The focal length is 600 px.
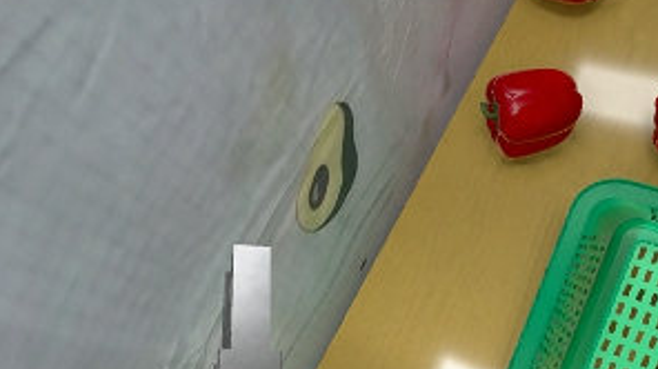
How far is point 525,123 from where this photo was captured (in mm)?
531

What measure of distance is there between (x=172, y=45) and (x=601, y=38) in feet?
1.579

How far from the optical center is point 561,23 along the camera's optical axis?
0.630 metres

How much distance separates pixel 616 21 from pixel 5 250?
0.590m

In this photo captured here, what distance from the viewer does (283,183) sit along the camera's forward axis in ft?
1.351

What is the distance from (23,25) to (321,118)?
235 millimetres

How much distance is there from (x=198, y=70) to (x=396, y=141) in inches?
10.47

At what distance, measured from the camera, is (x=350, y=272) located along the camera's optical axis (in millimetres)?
547

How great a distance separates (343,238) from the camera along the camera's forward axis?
51.8 centimetres

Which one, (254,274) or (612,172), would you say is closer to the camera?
(254,274)

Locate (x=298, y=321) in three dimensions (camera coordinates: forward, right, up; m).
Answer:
(0.496, -0.026, -0.114)

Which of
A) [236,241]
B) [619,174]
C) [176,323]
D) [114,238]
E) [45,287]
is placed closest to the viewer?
[45,287]

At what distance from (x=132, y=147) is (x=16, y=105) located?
0.063 metres

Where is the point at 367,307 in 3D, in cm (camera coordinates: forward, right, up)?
(57.7, 3.6, -11.9)

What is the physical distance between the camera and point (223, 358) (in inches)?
8.81

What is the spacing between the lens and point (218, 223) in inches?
14.25

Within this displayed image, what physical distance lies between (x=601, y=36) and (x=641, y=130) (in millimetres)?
106

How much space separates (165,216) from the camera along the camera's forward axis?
0.312 m

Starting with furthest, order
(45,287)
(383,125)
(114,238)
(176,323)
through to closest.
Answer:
(383,125) → (176,323) → (114,238) → (45,287)

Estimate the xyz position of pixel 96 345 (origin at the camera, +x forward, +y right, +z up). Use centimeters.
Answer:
(29.0, -11.7, -8.1)

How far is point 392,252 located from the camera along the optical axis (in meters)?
0.590

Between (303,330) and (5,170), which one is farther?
(303,330)

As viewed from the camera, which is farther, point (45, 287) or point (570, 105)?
point (570, 105)
